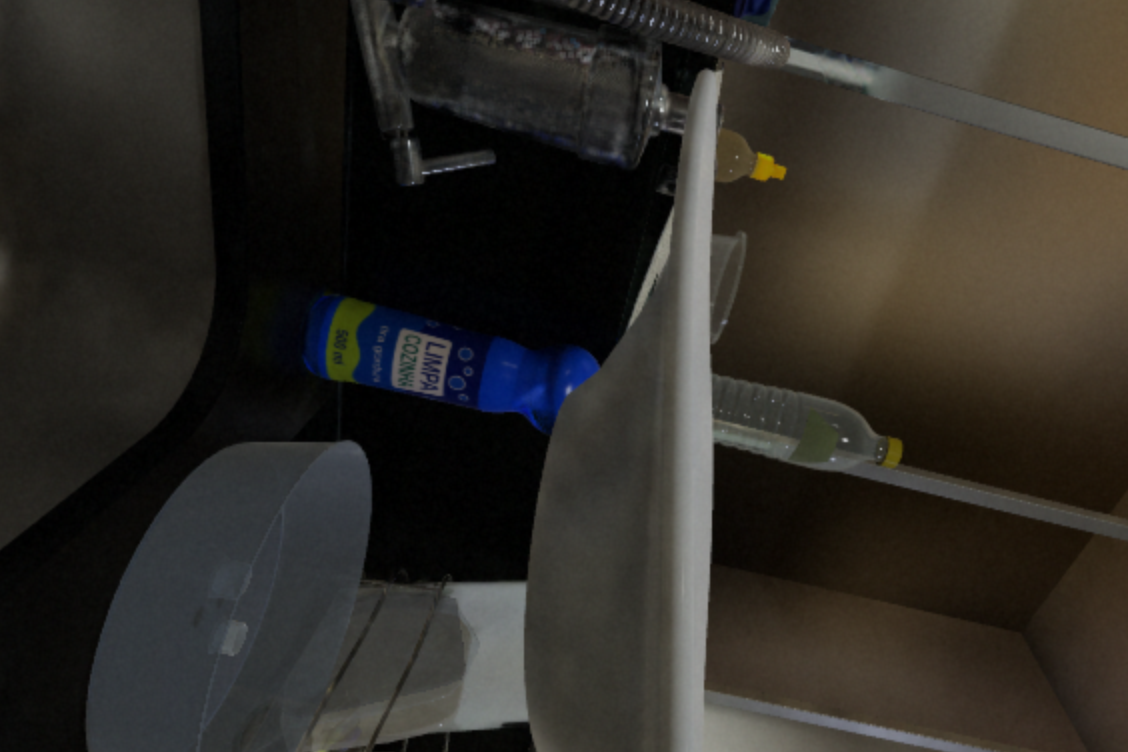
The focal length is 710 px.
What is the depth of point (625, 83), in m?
0.39
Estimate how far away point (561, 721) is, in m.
0.14
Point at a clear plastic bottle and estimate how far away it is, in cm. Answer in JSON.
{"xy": [833, 445], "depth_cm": 68.0}
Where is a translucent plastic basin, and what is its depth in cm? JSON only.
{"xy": [227, 609], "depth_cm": 37.7}
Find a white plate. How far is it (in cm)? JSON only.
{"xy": [631, 597], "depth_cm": 11.5}
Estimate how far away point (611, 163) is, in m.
0.43
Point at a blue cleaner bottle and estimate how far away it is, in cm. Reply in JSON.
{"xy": [507, 365], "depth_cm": 56.2}
